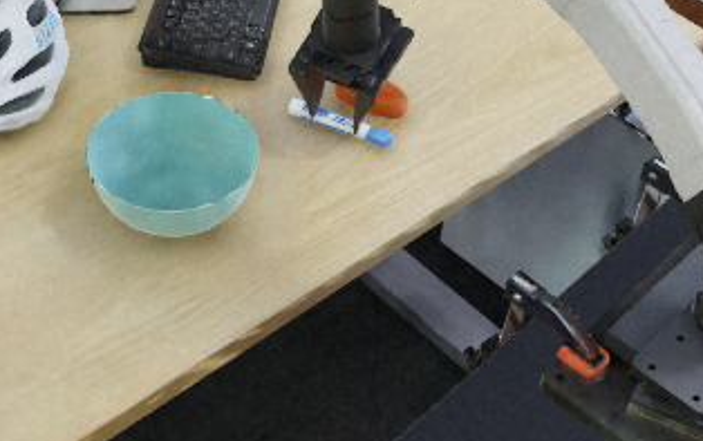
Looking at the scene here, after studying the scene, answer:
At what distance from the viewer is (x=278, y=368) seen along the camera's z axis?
2.09 meters

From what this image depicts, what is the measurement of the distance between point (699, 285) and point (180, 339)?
0.47 m

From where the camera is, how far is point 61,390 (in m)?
1.09

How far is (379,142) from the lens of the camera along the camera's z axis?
1.33 meters

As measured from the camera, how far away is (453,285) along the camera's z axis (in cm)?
224.2

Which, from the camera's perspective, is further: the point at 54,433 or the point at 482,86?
the point at 482,86

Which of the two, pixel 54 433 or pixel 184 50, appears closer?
pixel 54 433

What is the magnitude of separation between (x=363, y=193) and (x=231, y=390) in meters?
0.85

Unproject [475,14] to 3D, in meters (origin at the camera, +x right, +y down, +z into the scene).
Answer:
(0.152, -0.252, 1.516)

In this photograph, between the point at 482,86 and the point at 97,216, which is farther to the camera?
the point at 482,86

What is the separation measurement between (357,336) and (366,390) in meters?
0.12

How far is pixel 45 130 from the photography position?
1.32m

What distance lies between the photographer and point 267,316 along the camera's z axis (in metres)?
1.17

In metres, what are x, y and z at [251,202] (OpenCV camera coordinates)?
(-0.103, -0.018, 1.269)

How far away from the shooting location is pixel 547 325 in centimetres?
98.8

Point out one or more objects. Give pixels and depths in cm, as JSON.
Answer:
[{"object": "teal bowl", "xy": [164, 135], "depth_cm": 129.5}]

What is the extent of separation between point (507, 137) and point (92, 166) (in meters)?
0.45

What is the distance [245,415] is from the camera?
2.02 meters
